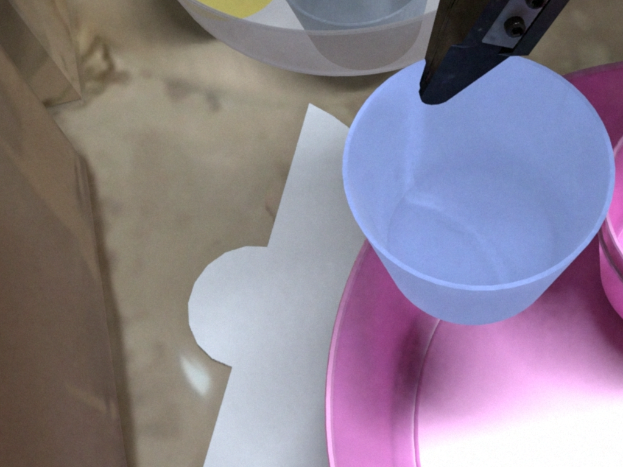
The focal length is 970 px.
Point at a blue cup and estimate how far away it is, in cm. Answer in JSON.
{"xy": [458, 168], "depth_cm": 31.2}
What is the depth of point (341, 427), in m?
0.327
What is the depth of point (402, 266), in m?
0.242
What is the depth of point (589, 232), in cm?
25.0
